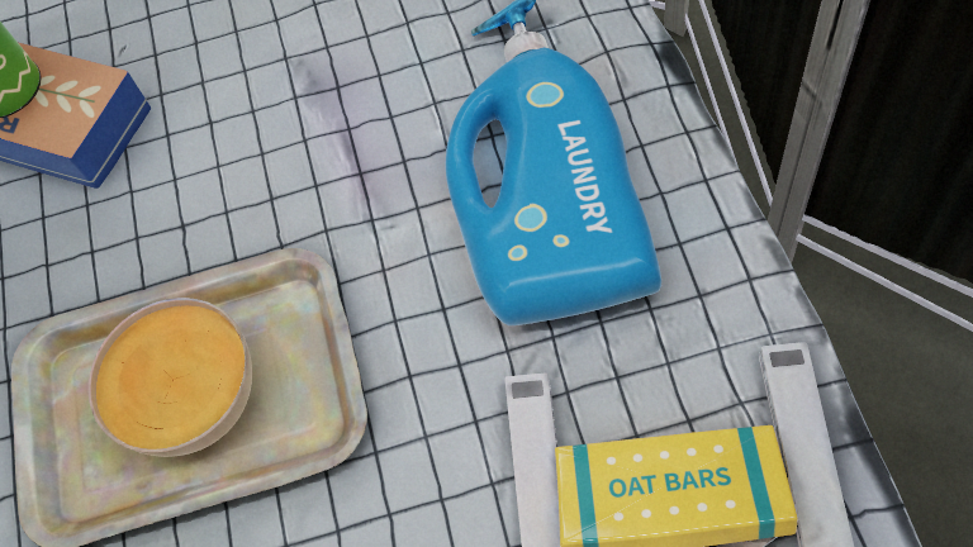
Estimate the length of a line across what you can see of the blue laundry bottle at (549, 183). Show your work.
Actual size ≈ 13.5 cm
Endpoints: (454, 212), (626, 161)
Size in pixels = √((626 − 454)² + (212 − 161)²) = 179 px
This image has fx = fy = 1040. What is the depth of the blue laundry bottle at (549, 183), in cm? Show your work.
Depth = focal length × actual size / size in pixels = 1040 × 13.5 / 179 = 78.4 cm
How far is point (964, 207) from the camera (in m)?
1.19
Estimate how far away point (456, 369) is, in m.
0.78
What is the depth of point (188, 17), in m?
0.96
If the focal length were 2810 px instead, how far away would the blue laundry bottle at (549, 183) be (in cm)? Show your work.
Depth = focal length × actual size / size in pixels = 2810 × 13.5 / 179 = 211.9 cm
